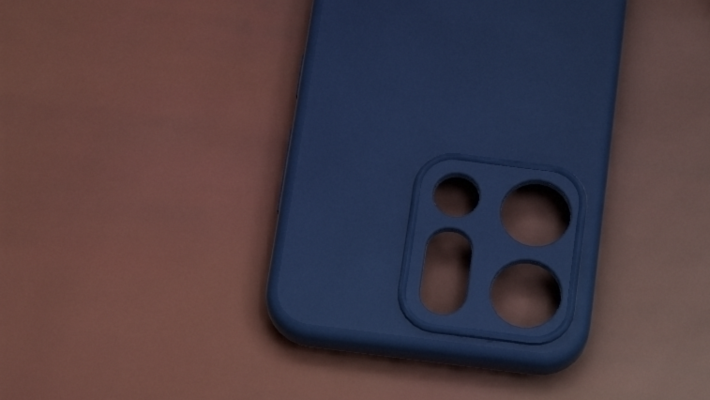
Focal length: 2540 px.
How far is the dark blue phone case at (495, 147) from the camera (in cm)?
58.1
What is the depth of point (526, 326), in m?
0.577
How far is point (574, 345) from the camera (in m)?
0.565
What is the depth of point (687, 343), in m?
0.577
